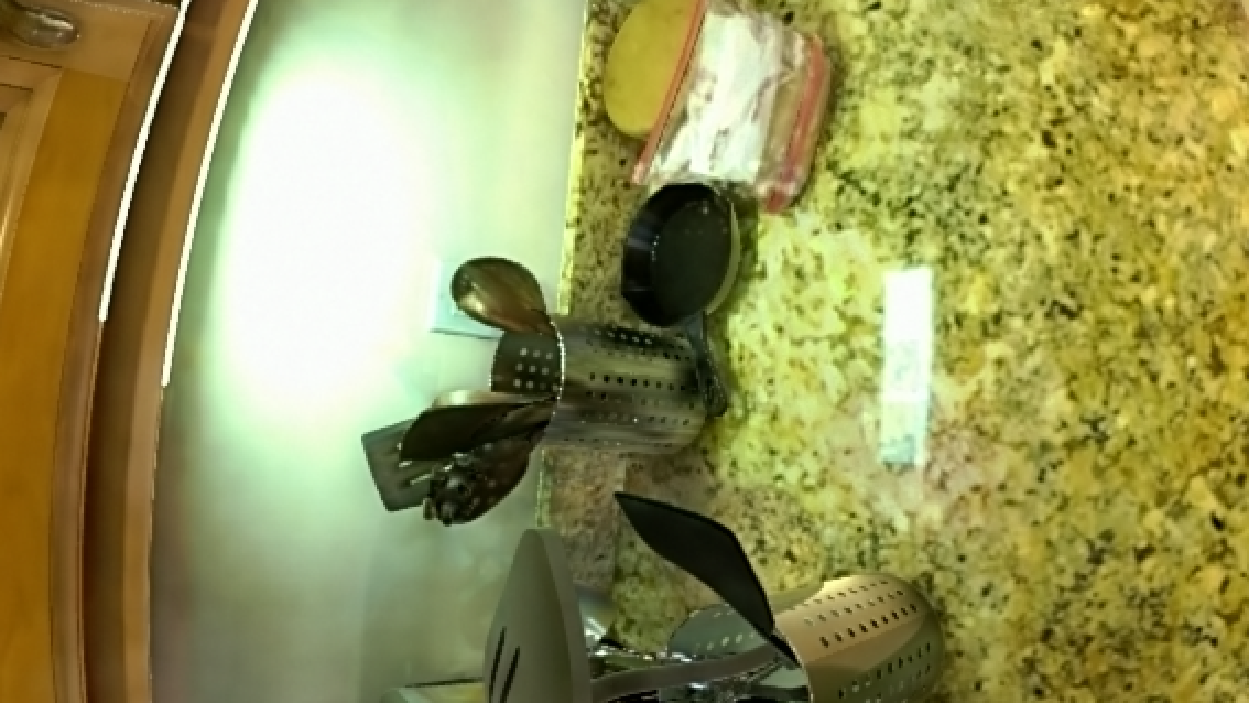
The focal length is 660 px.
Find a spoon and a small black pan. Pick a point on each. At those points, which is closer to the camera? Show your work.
Spoon: pixel (490, 285), depth ≈ 56.4 cm
Small black pan: pixel (692, 247), depth ≈ 67.2 cm
Compare the depths: 56.4 < 67.2
Closer to the camera: spoon
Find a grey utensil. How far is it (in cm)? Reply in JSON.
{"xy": [520, 688], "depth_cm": 10.4}
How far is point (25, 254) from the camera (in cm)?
17.6
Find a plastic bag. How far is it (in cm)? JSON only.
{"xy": [725, 122], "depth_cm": 54.5}
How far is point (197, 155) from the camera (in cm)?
23.3
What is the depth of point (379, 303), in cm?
59.0
